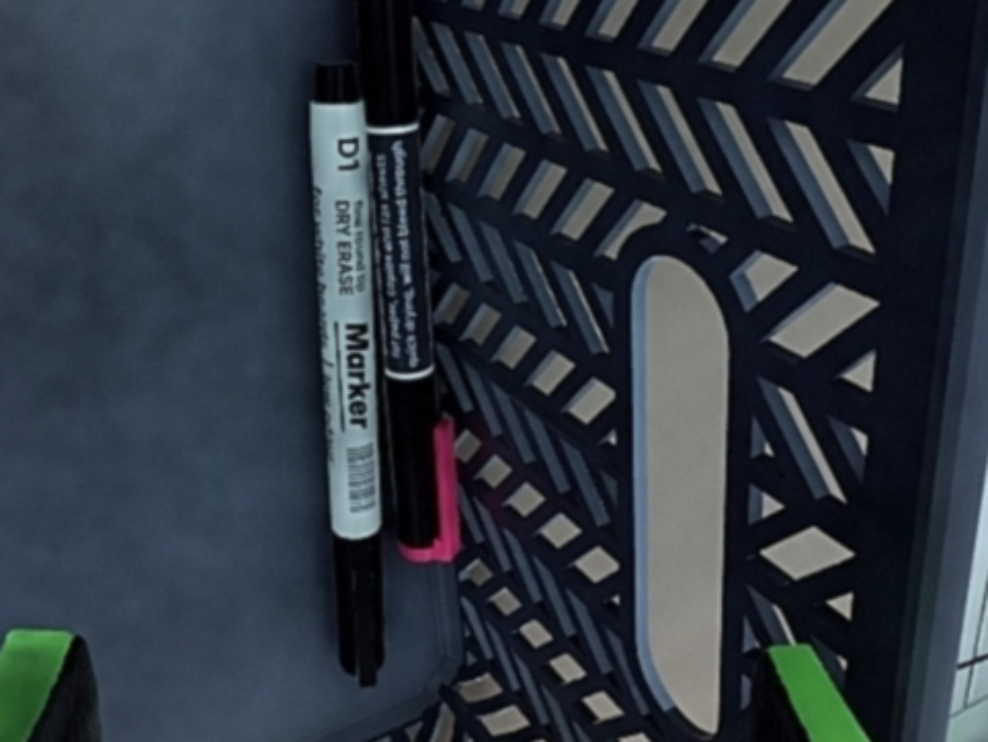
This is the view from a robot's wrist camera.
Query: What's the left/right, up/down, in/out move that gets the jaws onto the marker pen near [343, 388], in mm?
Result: Left: 17 mm / up: 13 mm / forward: 78 mm
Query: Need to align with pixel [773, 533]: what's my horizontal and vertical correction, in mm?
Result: Right: 47 mm / up: 15 mm
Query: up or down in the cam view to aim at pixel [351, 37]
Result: Up
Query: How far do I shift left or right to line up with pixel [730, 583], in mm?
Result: Right: 45 mm
